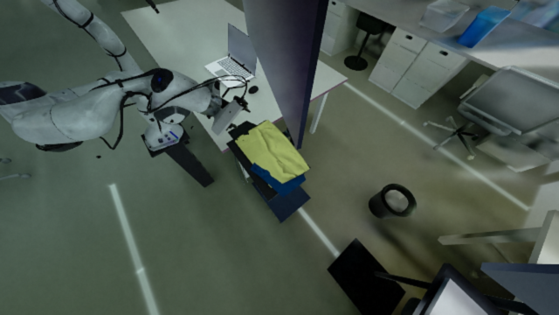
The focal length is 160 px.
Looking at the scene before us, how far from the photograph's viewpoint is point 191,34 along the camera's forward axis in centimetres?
168.9

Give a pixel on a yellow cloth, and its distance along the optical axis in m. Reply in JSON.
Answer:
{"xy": [265, 149], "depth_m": 0.847}

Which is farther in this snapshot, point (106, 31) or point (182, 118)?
point (106, 31)

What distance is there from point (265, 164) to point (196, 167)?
32.55 inches

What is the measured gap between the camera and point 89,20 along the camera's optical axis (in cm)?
92.7

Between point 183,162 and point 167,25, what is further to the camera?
point 167,25

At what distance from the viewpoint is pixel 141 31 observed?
66.66 inches

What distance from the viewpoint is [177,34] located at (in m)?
1.680

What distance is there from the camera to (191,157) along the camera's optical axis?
1.243 meters

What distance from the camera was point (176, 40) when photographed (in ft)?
5.322

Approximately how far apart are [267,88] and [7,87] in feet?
3.724

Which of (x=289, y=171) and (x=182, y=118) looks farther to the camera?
(x=289, y=171)

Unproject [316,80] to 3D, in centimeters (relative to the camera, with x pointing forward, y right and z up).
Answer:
(138.2, 31.2, 65.1)

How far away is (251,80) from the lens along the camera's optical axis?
53.42 inches

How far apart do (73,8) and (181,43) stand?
84.7cm

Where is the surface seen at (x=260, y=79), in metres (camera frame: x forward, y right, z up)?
(1.366, -0.156, 0.650)

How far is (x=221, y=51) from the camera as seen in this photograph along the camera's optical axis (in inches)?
61.18

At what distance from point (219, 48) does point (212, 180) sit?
1283 mm
